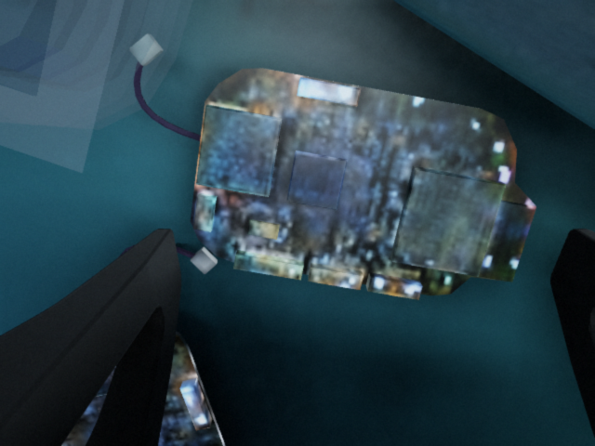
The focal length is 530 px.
camera-to-point at (427, 167) distance:
0.100 m
the point at (427, 167) distance from the point at (109, 287):
0.061 m
camera range to the point at (239, 197):
0.102 m
the point at (564, 42) depth value:
0.068 m
range to the point at (489, 179):
0.101 m
range the point at (244, 120) to the point at (564, 42):
0.053 m
nearest to cam (the point at (208, 108)|the point at (109, 287)):
The point at (109, 287)
camera-to-point at (244, 120) distance:
0.096 m
